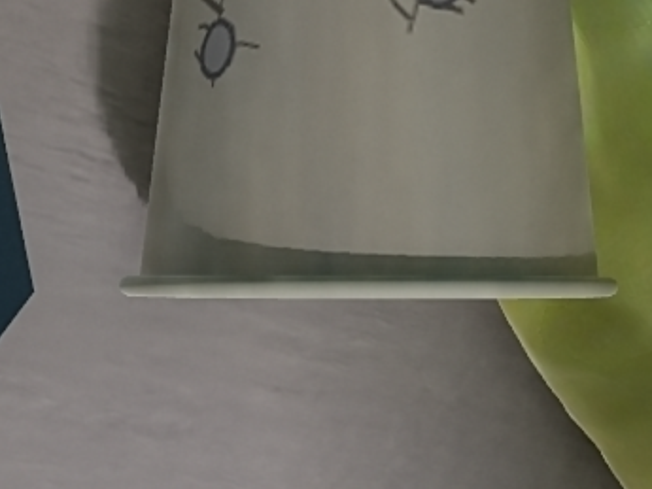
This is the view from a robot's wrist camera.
[INFO] far object the spot at (450, 93) vs the spot at (613, 389): The spot at (613, 389).
[INFO] the spot at (431, 210) depth estimate: 0.120 meters.
[INFO] the spot at (533, 199) depth: 0.126 meters.
[INFO] the spot at (531, 85) distance to camera: 0.128 meters.
[INFO] estimated depth of the spot at (324, 82): 0.122 meters.
